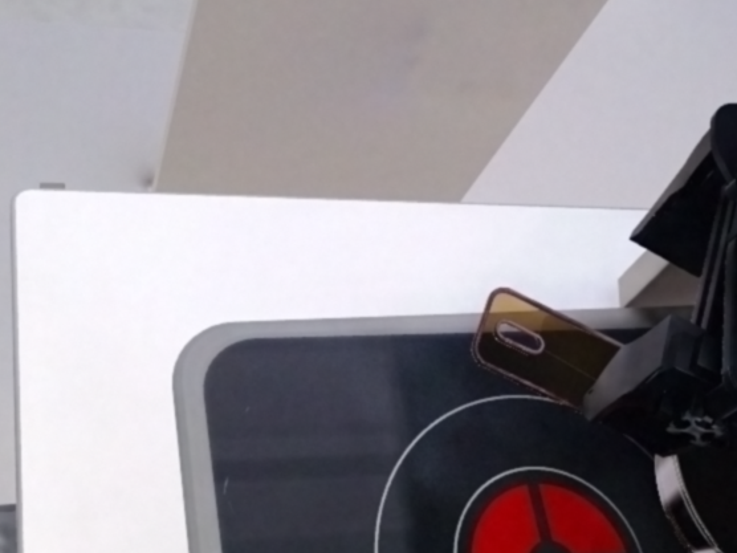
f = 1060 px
(1) Depth of the point at column 184, row 452 from the viewer (cm)?
Solution: 29.3
(2) Quick one: depth of the point at column 439, row 483 (cm)?
Solution: 31.1
(3) Based on this photo, what's the distance between the point at column 439, row 483 and the point at column 184, row 452 (cm)?
Solution: 7.5
(4) I need to know which is nearer the camera, the point at column 33, row 7 or the point at column 190, row 219.
Solution: point at column 190, row 219
